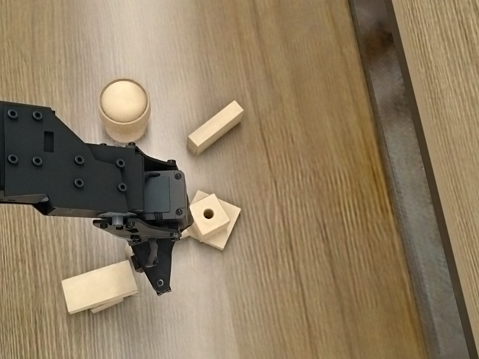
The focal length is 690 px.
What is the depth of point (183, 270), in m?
0.64
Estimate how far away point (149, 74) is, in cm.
69.7
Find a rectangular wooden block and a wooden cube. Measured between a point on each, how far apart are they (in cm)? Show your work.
Rectangular wooden block: pixel (89, 294), depth ~ 58.3 cm
Wooden cube: pixel (200, 210), depth ~ 62.2 cm
Gap in the image plane ~ 11.5 cm
Depth gap = 62.2 - 58.3 = 3.9 cm
Straight-line distance = sqrt(gap in the image plane**2 + depth gap**2) = sqrt(11.5**2 + 3.9**2) = 12.1 cm
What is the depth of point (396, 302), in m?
0.66
